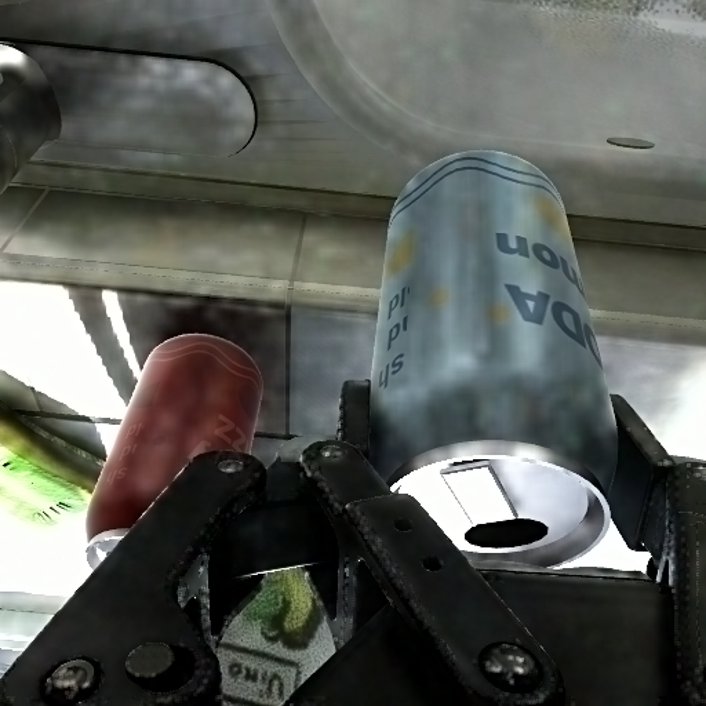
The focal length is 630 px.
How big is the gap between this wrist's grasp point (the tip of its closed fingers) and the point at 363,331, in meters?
0.171

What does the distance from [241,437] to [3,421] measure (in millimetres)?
177

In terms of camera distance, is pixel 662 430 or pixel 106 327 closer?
pixel 106 327

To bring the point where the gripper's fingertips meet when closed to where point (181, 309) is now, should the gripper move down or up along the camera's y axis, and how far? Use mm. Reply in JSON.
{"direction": "up", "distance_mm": 40}

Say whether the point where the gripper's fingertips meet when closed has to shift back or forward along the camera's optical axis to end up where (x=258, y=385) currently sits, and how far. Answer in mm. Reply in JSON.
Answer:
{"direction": "forward", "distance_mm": 173}

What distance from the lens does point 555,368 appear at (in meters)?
0.133

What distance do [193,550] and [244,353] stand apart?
0.819 feet

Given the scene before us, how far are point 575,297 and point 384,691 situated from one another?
0.113 metres

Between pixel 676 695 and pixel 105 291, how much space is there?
31.2cm

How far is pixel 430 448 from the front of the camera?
129 millimetres

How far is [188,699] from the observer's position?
2.77 inches

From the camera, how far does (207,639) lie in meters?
0.103

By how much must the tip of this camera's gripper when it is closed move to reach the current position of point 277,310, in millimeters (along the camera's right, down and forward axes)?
(-72, -39, 159)

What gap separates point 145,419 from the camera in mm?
294

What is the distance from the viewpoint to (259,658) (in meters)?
0.375

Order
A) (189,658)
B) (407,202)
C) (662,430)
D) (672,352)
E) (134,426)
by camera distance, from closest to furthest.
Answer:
(189,658)
(407,202)
(134,426)
(672,352)
(662,430)

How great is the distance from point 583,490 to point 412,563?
0.207 feet

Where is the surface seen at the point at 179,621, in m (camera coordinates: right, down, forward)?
(-0.022, 0.034, 0.080)

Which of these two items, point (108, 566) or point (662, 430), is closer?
point (108, 566)

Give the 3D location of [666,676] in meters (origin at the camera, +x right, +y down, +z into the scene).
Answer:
(0.038, 0.040, 0.077)

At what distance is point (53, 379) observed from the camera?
377mm

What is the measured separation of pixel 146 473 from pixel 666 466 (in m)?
0.210

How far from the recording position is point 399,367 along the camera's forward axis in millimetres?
144

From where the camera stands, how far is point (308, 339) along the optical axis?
0.343 m

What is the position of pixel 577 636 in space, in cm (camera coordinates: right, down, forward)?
(2.9, 3.7, 8.3)

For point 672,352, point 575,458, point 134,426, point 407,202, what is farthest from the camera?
point 672,352
